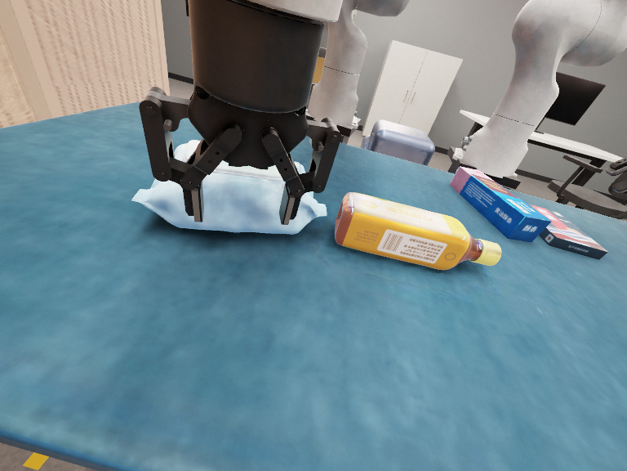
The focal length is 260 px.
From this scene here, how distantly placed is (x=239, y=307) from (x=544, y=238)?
1.858 feet

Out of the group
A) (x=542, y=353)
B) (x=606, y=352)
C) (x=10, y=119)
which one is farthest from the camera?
(x=10, y=119)

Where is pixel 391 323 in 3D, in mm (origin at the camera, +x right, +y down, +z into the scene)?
(76, 85, 249)

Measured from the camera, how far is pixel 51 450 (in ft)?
0.451

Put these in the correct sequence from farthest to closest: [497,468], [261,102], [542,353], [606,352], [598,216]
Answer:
[598,216] → [606,352] → [542,353] → [497,468] → [261,102]

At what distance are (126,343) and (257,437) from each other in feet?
0.372

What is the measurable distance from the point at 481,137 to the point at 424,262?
0.603 meters

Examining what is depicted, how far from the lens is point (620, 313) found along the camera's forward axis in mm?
348

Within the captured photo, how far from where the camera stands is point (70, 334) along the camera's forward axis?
0.180m

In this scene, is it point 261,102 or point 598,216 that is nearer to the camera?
point 261,102

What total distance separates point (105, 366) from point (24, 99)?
0.858 meters

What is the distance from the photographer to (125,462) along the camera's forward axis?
0.137 m

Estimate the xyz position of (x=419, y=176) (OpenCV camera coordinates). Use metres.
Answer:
(0.260, -0.145, 0.629)

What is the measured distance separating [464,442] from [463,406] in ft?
0.085

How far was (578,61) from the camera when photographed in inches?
23.63

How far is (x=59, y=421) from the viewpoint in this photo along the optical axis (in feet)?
0.470

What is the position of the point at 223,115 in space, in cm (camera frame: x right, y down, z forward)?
(-6.1, -8.1, 17.2)

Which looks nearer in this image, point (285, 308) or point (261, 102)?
point (261, 102)

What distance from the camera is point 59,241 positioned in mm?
240

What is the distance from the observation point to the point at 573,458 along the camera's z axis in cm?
18.7

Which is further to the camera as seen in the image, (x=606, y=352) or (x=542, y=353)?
(x=606, y=352)

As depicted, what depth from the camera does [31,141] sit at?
1.210 ft

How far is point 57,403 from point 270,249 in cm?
19.5
